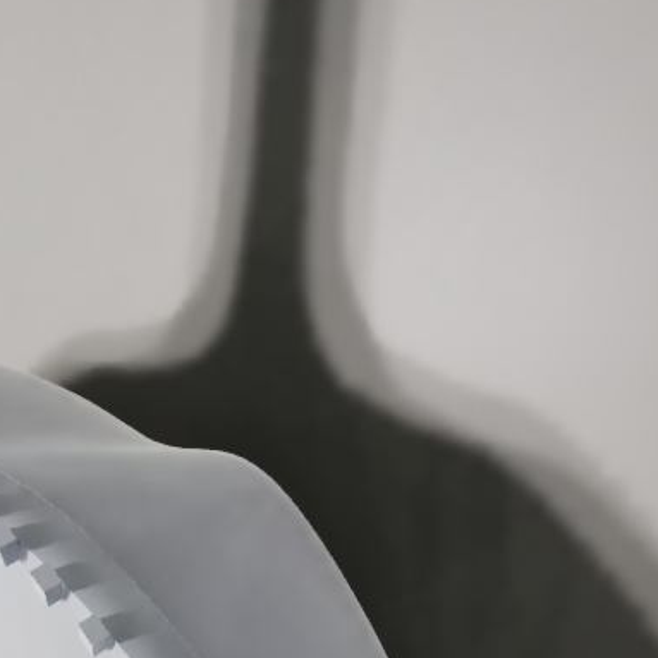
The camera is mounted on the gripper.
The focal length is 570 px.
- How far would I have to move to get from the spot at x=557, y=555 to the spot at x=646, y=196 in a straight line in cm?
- 7.3 centimetres.
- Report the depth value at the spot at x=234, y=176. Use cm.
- 15.7 centimetres.
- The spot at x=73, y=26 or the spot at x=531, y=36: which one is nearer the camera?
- The spot at x=531, y=36.
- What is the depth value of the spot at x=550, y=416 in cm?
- 11.3 centimetres.
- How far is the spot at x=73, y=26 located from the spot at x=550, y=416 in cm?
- 16.6 centimetres.
